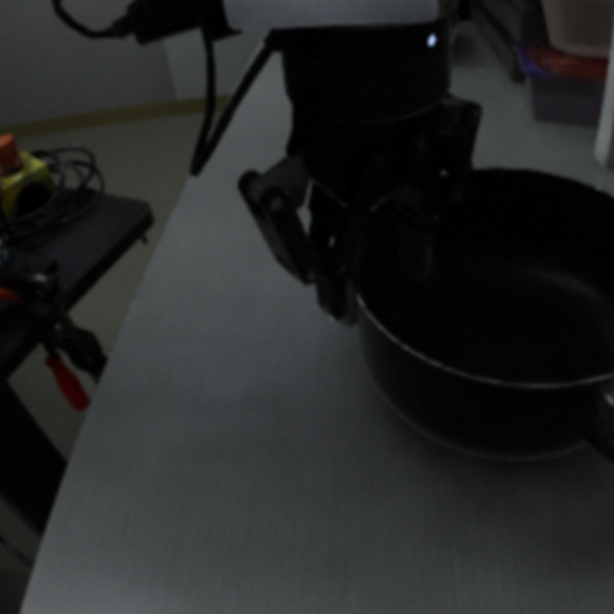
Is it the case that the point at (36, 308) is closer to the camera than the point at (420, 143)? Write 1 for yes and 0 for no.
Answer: 0
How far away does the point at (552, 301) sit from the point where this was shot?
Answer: About 49.2cm
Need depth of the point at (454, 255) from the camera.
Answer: About 52.9cm
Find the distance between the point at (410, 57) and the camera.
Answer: About 20.6cm
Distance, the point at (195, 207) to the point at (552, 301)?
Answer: About 41.9cm
